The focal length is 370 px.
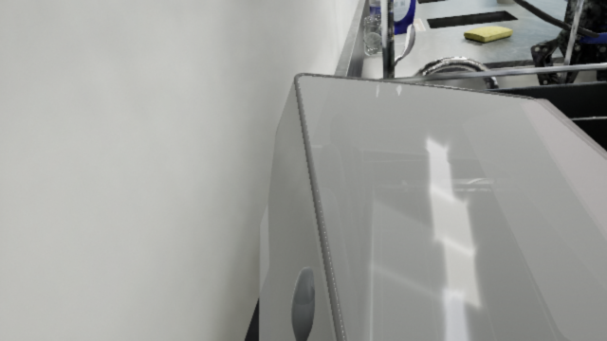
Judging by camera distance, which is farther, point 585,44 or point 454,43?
point 454,43

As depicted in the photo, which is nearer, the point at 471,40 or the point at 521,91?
the point at 521,91

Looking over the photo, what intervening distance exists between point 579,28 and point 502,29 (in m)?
0.563

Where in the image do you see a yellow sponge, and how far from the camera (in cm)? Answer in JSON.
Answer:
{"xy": [483, 34], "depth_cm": 88.6}

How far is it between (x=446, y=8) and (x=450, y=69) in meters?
0.643

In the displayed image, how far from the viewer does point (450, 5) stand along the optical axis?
4.399 feet

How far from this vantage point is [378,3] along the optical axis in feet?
3.108

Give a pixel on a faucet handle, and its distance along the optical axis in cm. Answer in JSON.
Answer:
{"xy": [412, 40], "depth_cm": 69.2}

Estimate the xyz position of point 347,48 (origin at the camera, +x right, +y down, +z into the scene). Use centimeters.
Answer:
(7.6, -20.9, 63.2)

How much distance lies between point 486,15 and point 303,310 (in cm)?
131.4

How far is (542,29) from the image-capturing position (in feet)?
3.012

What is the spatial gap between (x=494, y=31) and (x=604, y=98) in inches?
28.97

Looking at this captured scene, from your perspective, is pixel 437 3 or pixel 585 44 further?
pixel 437 3

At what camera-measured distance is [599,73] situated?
0.447 meters

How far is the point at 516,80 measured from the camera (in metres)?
0.782

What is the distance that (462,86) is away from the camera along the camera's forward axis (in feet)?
2.651

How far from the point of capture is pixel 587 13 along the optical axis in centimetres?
41.7

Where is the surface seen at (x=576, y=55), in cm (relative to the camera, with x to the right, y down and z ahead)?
(34.0, -14.4, 45.8)

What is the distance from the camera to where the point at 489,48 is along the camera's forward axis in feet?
2.786
